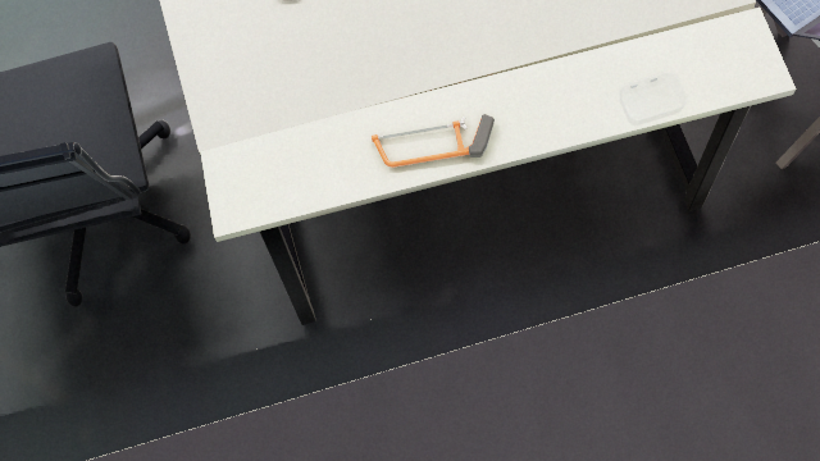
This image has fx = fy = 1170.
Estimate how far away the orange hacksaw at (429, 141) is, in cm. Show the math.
Real span ≈ 23.0 cm
Endpoints: (377, 148), (490, 134)
Span in the image = √((490 − 377)² + (148 − 134)²) = 114 px
Distance = focal length × real span ÷ span in the image = 1170 × 23.0 ÷ 114 = 236.1 cm
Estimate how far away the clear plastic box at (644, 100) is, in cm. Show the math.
Real span ≈ 13.0 cm
Endpoints: (622, 107), (683, 88)
Span in the image = √((683 − 622)² + (107 − 88)²) = 64 px
Distance = focal length × real span ÷ span in the image = 1170 × 13.0 ÷ 64 = 237.7 cm
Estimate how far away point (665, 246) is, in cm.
305.7
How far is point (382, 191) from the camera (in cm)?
233.4
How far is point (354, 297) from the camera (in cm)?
304.5
